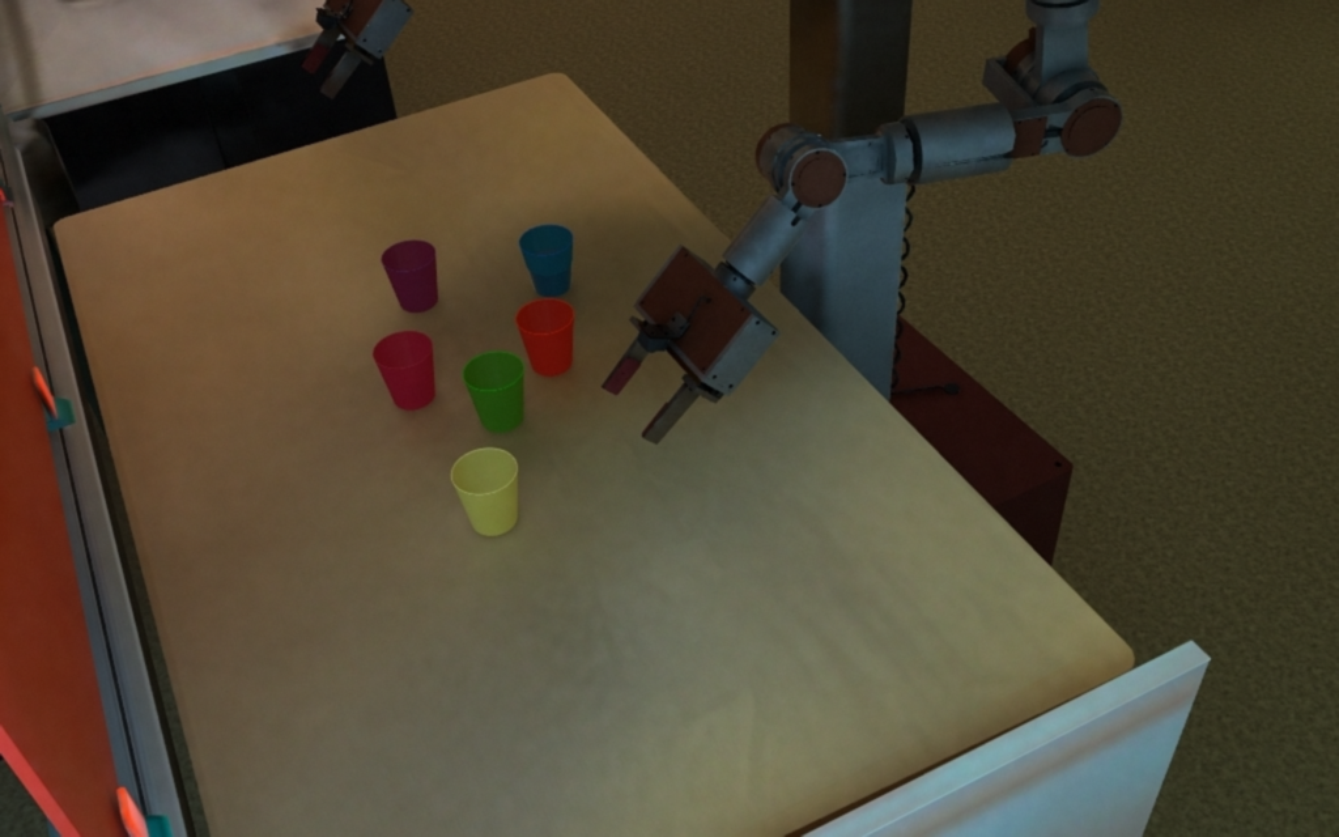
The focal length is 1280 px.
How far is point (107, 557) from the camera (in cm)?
145.0
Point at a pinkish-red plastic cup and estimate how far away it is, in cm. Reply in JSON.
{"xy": [404, 362], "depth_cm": 168.3}
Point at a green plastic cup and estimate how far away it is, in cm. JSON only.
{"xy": [491, 400], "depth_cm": 157.4}
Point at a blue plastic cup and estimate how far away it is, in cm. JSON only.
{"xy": [547, 268], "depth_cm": 178.7}
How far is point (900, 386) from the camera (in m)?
2.290
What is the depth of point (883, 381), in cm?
208.9
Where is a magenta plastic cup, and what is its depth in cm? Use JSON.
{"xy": [413, 281], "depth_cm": 177.4}
